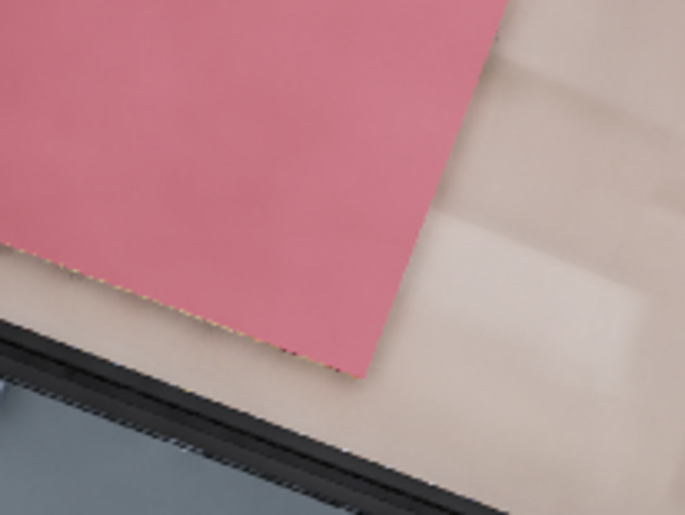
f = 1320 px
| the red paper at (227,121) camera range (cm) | 60.3 |
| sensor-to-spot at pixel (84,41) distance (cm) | 60.9 |
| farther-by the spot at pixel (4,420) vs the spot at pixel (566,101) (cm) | 73.2 |
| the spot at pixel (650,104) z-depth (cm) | 63.0 |
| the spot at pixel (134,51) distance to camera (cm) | 60.9 |
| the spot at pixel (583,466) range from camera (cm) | 57.7 |
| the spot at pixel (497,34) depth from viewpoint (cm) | 63.3 |
